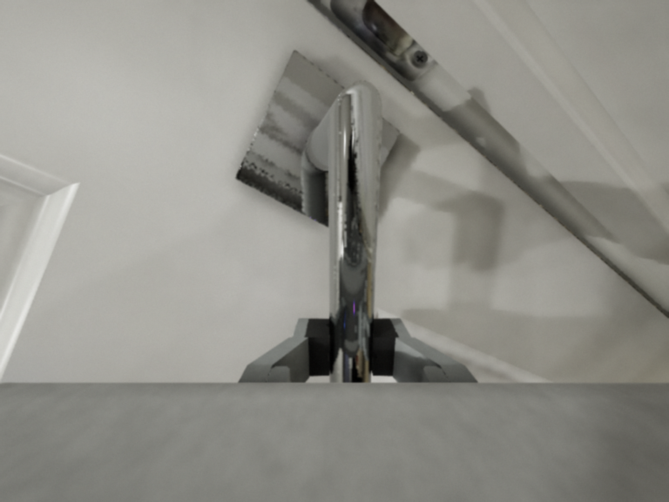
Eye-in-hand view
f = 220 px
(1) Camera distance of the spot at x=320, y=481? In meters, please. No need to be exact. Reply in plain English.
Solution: It's roughly 0.03 m from the lens.
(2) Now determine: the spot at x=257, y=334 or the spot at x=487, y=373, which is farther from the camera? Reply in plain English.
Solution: The spot at x=487, y=373 is further.
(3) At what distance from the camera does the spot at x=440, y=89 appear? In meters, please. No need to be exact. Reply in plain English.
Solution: Somewhere near 0.13 m.
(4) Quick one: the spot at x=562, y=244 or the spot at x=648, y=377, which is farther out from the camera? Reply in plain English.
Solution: The spot at x=648, y=377 is further.
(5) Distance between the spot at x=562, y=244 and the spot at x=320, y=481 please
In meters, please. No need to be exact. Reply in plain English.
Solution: About 0.26 m, straight-line.
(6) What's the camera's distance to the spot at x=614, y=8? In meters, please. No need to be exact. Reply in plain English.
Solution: I'd say 0.07 m.
